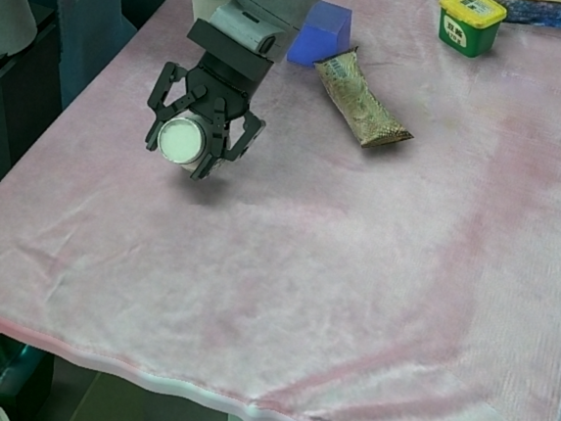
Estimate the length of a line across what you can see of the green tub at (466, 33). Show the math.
Physical size ≈ 8.4 cm
Edge pixels: (439, 28), (494, 40)
Apparent size = sqrt((494 - 439)^2 + (40 - 28)^2) = 56 px
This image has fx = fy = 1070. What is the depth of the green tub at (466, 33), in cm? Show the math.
Depth = focal length * physical size / apparent size = 1070 * 8.4 / 56 = 160.5 cm
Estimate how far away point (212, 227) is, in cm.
126.4
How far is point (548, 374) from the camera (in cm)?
115.9
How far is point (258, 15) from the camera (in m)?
1.20
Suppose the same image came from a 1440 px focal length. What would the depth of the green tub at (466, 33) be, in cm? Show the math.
Depth = focal length * physical size / apparent size = 1440 * 8.4 / 56 = 216.0 cm
